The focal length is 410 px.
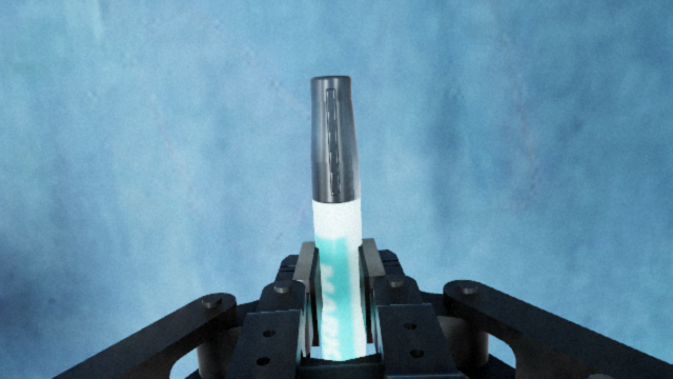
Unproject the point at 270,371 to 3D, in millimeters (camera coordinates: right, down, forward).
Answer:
(-11, 31, 71)

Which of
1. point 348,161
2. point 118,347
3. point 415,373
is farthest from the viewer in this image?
point 348,161

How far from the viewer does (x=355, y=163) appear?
13.8 centimetres

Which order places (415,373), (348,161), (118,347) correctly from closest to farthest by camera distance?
(415,373) → (118,347) → (348,161)

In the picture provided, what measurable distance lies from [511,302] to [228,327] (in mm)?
70

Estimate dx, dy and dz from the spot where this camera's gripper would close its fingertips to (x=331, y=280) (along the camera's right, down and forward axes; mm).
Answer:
(-3, 2, -7)

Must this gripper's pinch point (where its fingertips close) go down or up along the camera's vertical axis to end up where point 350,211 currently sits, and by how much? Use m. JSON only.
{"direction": "up", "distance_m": 0.023}

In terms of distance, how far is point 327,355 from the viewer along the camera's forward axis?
0.502ft

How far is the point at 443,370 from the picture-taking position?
68 millimetres

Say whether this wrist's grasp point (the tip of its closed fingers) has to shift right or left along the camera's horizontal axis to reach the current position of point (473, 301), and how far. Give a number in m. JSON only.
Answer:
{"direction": "right", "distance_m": 0.032}

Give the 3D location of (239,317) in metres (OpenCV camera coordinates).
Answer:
(-0.026, 0.034, 0.109)

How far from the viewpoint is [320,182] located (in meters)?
0.137

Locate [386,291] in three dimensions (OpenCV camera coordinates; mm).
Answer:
(13, 27, 108)

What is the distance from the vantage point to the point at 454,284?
0.109 m

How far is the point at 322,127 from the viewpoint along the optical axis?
0.435 ft

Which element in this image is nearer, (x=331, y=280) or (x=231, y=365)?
(x=231, y=365)

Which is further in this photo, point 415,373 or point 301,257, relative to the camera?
point 301,257

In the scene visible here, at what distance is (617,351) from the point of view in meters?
0.079

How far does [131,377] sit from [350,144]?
0.287ft

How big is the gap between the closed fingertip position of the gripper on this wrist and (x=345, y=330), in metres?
0.021

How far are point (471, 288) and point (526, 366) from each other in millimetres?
22

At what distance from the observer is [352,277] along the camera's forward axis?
144mm

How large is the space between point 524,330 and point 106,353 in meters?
0.089

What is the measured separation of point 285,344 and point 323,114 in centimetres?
7.6

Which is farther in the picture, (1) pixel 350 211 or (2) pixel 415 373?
(1) pixel 350 211

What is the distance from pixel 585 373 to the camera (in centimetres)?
7.6

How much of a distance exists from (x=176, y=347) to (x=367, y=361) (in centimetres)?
4.3
